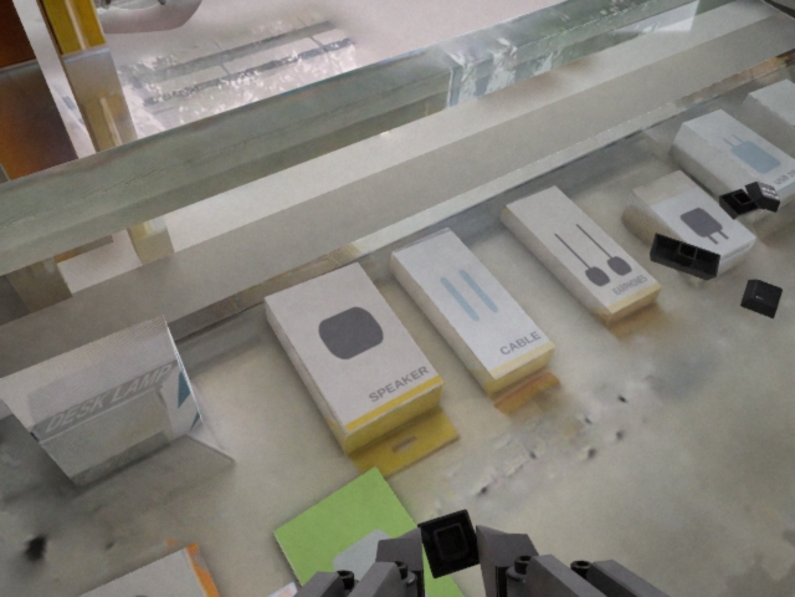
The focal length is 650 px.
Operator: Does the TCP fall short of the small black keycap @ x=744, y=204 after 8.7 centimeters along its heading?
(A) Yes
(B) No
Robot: A
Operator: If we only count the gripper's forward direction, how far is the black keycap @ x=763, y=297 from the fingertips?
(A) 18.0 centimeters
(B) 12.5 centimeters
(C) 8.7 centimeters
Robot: B
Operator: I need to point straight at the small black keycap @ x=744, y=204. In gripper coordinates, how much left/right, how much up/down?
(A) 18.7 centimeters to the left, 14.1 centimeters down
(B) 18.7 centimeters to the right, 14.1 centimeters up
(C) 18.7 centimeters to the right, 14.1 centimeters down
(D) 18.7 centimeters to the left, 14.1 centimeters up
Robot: B
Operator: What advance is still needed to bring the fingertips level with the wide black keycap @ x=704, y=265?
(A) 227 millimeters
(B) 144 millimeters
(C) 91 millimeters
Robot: B
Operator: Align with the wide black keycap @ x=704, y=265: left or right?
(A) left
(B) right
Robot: B
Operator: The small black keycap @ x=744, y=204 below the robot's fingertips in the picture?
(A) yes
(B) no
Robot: B
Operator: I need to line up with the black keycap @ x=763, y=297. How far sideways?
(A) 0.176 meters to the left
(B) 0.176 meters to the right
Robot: B
